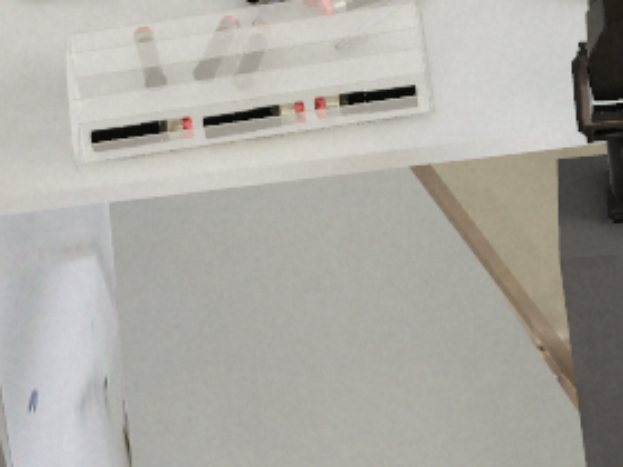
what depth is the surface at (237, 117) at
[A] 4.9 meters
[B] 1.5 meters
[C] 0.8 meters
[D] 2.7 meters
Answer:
[D]
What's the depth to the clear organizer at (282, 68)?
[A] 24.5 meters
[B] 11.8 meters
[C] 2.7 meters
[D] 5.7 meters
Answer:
[C]
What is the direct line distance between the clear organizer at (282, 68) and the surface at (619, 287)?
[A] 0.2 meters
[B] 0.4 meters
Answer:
[B]
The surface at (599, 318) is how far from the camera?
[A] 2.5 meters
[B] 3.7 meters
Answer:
[A]
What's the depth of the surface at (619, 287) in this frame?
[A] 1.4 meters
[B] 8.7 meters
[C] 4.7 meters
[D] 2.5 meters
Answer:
[D]
